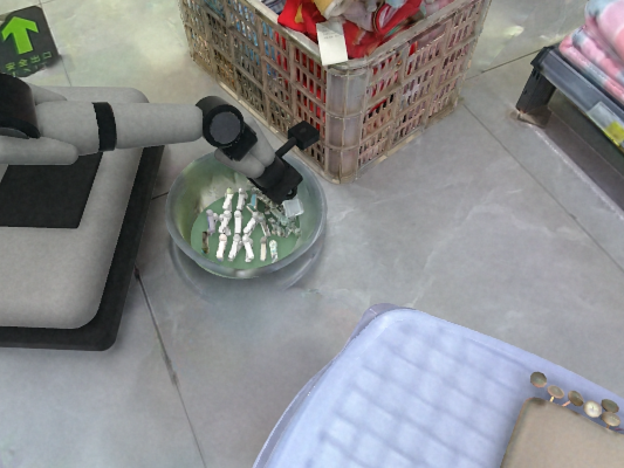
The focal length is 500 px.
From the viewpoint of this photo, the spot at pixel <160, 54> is 125.3 centimetres away.
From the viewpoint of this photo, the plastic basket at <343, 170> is 100.5 centimetres away.
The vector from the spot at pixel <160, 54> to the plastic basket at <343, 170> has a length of 60.8 centimetres.
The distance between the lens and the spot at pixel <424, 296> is 89.8 centimetres.
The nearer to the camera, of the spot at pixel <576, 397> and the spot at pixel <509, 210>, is the spot at pixel <576, 397>.
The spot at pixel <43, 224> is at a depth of 73.9 centimetres.
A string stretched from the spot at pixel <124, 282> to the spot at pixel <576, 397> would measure 69.0 centimetres.
